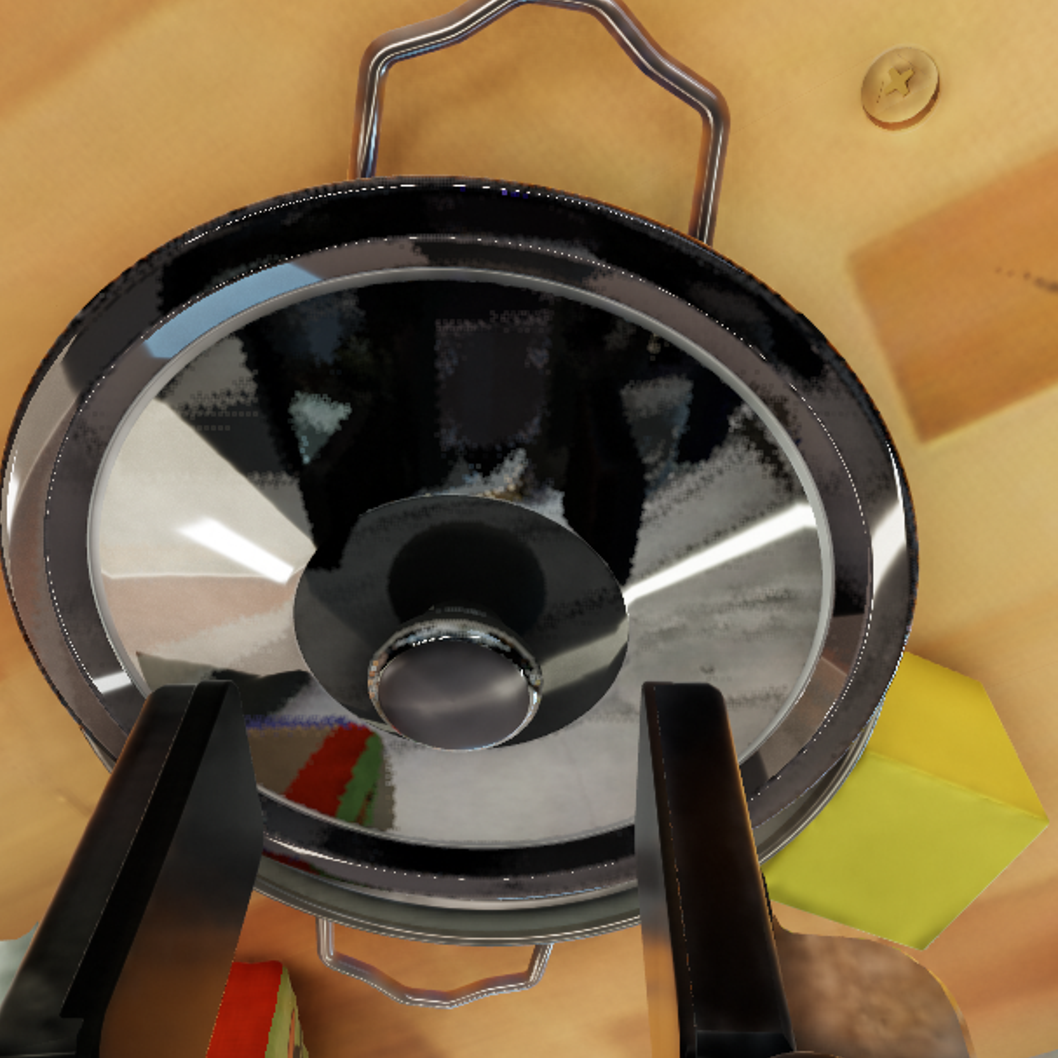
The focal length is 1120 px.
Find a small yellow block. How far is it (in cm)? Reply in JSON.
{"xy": [898, 820], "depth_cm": 14.5}
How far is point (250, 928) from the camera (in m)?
0.204
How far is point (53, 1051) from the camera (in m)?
0.069
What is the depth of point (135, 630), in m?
0.126
